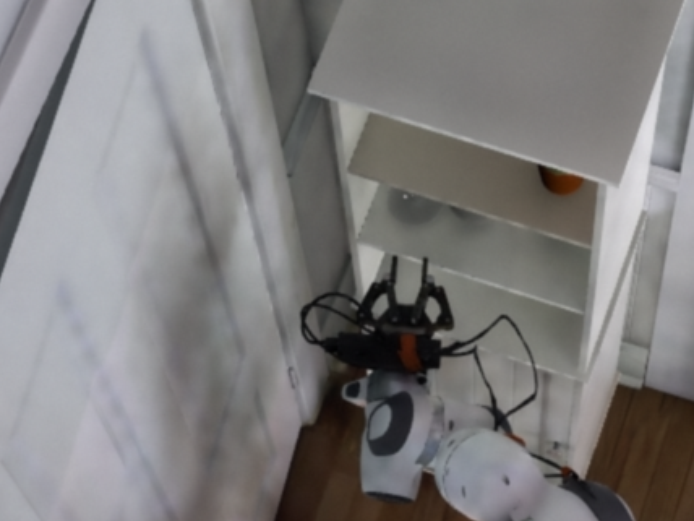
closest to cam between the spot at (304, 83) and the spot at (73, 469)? The closer one is the spot at (73, 469).
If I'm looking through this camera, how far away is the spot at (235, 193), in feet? I'd say 11.0 feet.
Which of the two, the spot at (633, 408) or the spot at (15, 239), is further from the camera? That would be the spot at (633, 408).
